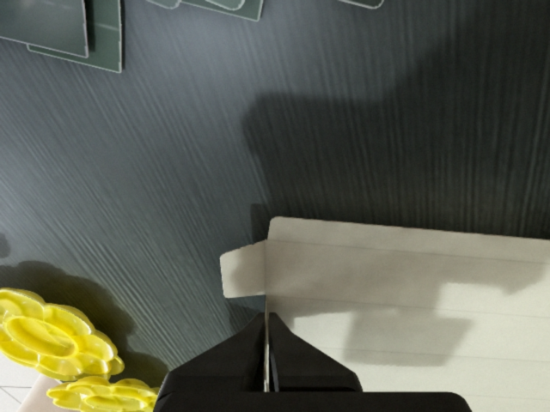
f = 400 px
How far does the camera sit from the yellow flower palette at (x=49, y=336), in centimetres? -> 23.5 centimetres
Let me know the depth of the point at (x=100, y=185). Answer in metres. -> 0.165 metres
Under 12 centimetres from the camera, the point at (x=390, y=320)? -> nope
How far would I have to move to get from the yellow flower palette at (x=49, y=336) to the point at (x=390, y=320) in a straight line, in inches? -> 7.6 inches
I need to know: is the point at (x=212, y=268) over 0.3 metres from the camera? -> nope
